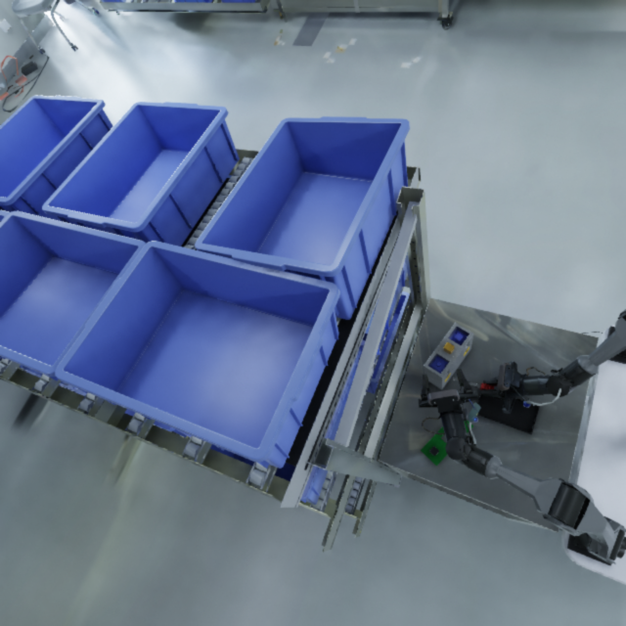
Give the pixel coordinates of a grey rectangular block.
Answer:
[450,353]

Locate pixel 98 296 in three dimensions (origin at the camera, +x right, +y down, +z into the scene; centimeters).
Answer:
(-58.8, -4.4, 119.0)

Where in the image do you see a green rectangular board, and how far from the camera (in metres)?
[435,449], 1.345 metres

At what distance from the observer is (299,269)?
0.861 meters

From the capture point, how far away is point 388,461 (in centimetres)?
139.6

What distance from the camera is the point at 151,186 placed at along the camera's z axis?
1415mm

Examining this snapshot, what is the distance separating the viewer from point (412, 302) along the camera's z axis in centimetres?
159.8

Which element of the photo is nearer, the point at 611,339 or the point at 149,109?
the point at 611,339

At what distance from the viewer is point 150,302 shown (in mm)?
1036

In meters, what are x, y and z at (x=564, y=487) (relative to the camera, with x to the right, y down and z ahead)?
(0.555, 0.385, 0.957)

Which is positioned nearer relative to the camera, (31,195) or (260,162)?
(260,162)

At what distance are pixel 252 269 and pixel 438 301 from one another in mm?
876

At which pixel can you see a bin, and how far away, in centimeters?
(334, 222), 116.2 centimeters

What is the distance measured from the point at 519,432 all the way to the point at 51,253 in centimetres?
152.0

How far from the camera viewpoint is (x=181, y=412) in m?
0.947

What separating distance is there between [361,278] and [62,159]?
105.8 cm

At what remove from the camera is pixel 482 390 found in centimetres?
135.3

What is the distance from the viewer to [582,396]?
4.346 ft

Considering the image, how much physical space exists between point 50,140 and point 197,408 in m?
1.338

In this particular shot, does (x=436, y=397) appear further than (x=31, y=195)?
No
